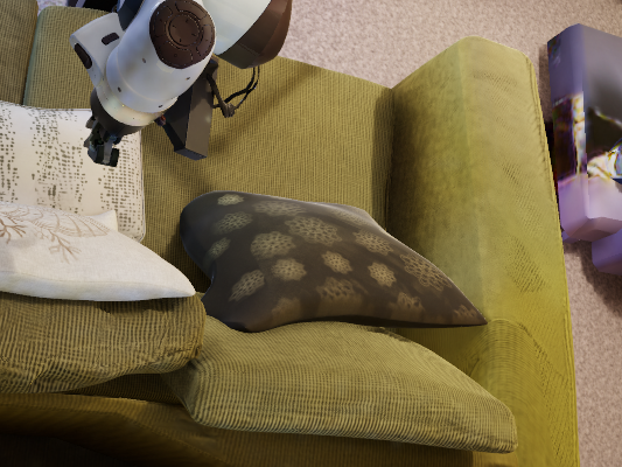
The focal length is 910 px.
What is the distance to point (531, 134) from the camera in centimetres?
192.8

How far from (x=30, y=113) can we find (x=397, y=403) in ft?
2.67

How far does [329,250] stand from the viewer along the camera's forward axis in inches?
65.19

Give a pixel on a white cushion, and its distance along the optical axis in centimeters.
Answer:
[61,266], 124.8 centimeters

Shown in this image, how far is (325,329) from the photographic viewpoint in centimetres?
156.4

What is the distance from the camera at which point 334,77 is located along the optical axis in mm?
2112

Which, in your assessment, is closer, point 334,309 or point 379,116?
point 334,309

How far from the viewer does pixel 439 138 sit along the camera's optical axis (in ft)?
6.50

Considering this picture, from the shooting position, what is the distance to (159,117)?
41.41 inches

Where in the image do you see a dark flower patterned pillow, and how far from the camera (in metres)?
[355,270], 1.643 metres

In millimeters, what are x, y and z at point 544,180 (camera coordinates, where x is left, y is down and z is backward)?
(-487, -111, -1906)

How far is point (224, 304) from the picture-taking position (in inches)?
62.26

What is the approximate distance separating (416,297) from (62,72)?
81.4 cm

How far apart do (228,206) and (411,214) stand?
45.8cm

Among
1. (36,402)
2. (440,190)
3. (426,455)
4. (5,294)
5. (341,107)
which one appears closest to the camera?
(5,294)

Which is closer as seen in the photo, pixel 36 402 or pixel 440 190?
pixel 36 402

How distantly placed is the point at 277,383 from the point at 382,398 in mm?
181

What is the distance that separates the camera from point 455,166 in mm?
1918

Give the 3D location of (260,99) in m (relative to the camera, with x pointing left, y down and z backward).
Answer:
(0.110, -0.292, -1.996)
